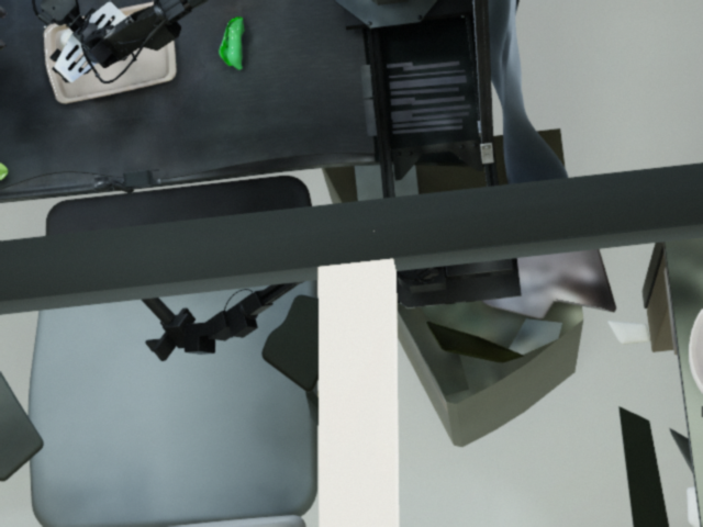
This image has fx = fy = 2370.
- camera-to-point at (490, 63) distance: 11.8 feet.
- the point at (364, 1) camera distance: 13.4 feet.
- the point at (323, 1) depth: 13.6 feet.
